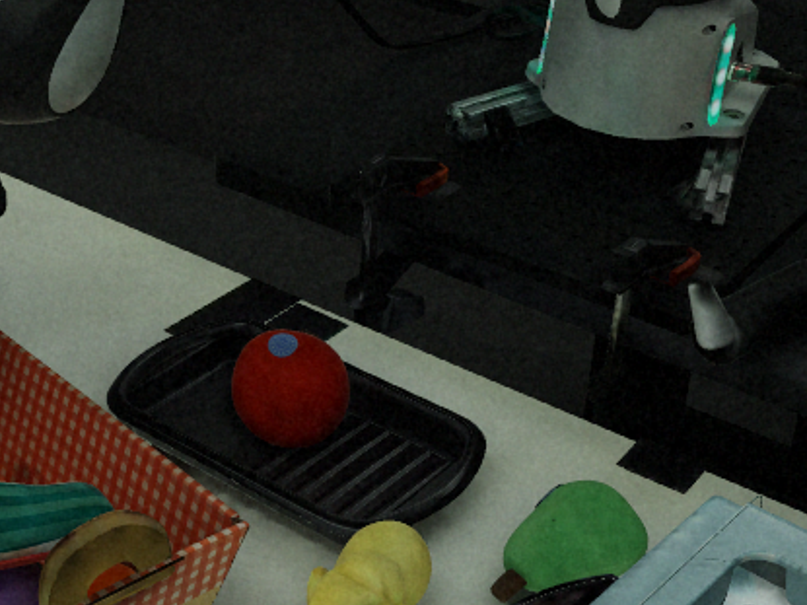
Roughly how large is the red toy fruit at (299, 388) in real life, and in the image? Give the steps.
Real size ≈ 7.9 cm
Endpoints: (231, 388), (349, 388)
Size in the image = 349 − 231 = 118 px
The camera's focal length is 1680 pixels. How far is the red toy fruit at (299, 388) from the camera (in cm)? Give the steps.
Distance from the camera = focal length × real size / size in the image = 1680 × 7.9 / 118 = 112.5 cm
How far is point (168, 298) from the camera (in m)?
1.32
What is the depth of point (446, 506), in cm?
109.5
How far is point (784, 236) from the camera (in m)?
1.27
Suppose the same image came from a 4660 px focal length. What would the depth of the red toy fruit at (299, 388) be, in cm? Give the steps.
Distance from the camera = focal length × real size / size in the image = 4660 × 7.9 / 118 = 312.0 cm
